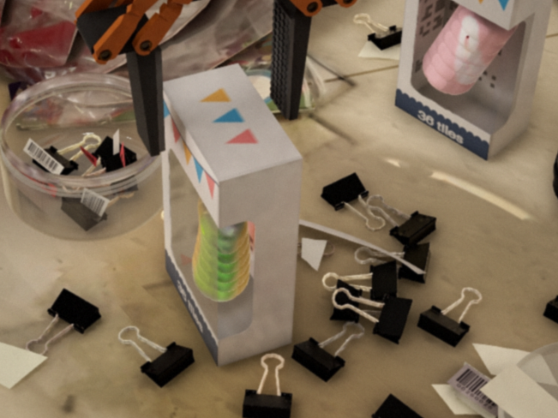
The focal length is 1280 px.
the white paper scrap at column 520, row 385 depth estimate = 0.662 m
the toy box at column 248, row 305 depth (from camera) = 0.674 m
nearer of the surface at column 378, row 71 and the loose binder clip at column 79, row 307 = the loose binder clip at column 79, row 307
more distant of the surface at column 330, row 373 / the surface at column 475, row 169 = the surface at column 475, row 169
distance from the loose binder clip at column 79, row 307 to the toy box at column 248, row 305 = 0.104 m
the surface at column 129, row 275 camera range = 0.744 m
